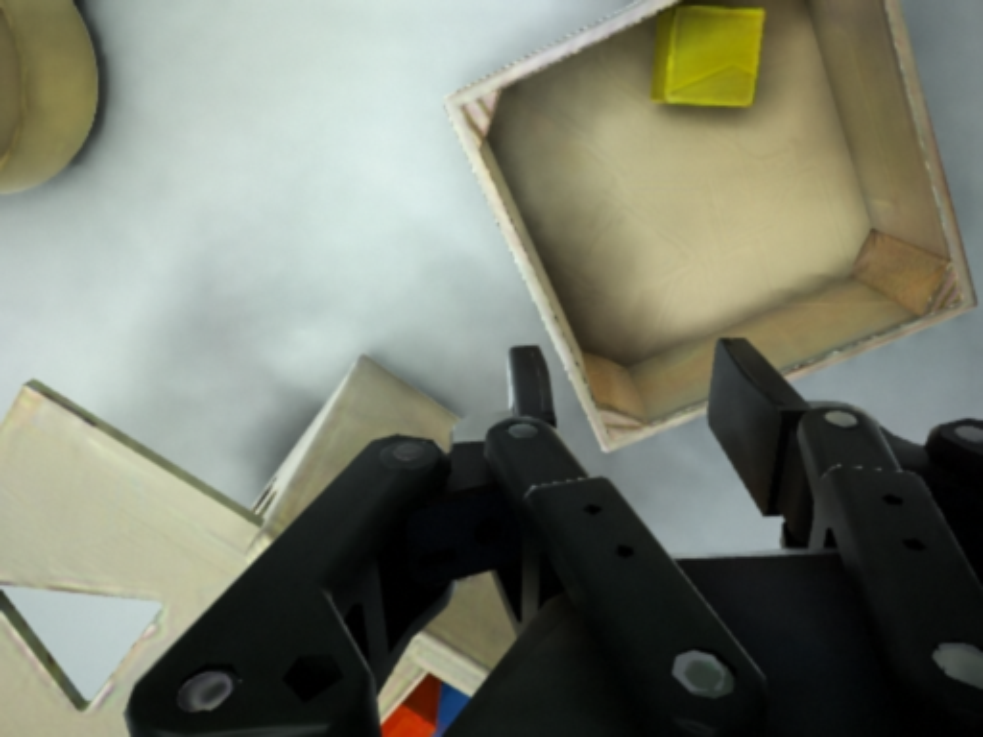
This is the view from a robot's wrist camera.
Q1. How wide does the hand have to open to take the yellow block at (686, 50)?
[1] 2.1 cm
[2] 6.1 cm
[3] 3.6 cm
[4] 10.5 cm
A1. 3

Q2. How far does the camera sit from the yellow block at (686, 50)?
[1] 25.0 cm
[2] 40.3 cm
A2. 1

